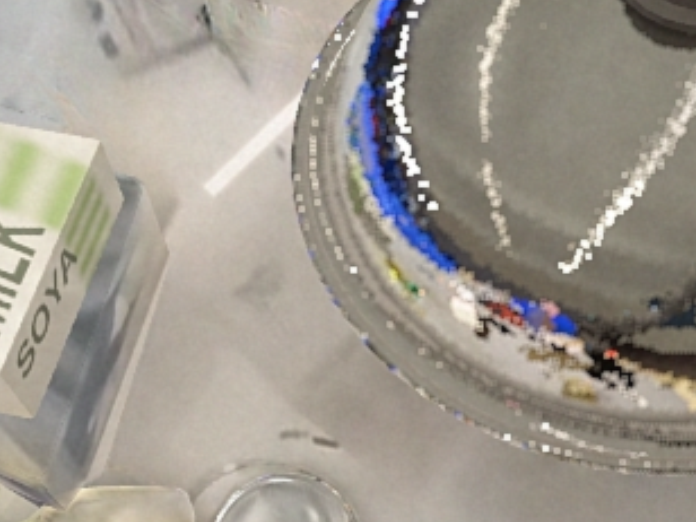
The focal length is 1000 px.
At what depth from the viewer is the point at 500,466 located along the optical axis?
0.476m

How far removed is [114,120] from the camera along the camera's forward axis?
603 millimetres

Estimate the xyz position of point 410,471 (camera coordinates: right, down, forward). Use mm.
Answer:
(30, 101, 476)

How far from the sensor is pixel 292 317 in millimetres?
524

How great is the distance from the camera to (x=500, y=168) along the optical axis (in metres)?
0.301

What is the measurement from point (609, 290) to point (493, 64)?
0.076 m

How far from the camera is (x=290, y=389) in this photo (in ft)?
1.646

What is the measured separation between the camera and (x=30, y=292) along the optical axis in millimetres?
402

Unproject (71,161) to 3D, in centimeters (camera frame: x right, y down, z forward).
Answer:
(-12.3, -4.4, 43.8)

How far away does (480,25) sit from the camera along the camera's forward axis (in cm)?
31.5

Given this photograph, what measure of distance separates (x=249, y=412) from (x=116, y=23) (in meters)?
0.292

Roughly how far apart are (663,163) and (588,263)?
0.112 ft

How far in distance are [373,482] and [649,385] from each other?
0.640ft

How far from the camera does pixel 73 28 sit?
2.120 ft

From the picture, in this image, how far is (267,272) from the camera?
54.0cm

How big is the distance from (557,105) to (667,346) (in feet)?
0.256

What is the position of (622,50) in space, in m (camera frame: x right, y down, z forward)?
(0.078, -0.060, 0.297)
